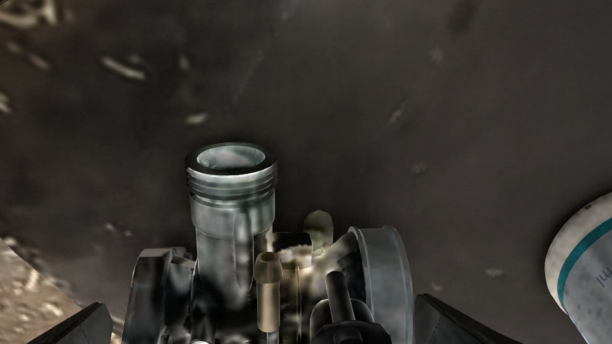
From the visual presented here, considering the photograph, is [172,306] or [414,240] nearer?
[172,306]

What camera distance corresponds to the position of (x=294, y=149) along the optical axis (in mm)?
153

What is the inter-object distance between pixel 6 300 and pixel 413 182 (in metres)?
0.180

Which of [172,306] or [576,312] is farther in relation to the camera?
[576,312]

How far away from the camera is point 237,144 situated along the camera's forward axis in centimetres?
13.8

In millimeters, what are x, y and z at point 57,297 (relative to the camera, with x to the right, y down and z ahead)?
(-108, 54, 217)

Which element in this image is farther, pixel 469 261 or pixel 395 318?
pixel 469 261

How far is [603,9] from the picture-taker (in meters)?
0.139

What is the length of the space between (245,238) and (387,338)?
0.040 meters

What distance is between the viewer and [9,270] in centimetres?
20.6

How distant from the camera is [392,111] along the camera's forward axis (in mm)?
149

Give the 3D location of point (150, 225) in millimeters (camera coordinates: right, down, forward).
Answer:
(-50, 17, 162)

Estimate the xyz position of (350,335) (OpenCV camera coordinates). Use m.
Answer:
(0.009, 0.034, 0.108)

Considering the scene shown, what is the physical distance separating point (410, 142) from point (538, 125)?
3.8 cm

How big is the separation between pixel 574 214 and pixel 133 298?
13.9 cm

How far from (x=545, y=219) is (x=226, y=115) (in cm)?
11.0

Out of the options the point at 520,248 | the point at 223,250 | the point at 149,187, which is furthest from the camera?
the point at 520,248

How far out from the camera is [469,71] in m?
0.145

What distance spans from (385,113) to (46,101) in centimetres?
9.5

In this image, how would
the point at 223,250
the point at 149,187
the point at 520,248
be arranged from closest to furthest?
the point at 223,250, the point at 149,187, the point at 520,248

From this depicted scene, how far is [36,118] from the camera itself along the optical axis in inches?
5.54

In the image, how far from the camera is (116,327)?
0.604 ft

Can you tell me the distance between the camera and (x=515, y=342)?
0.106 meters
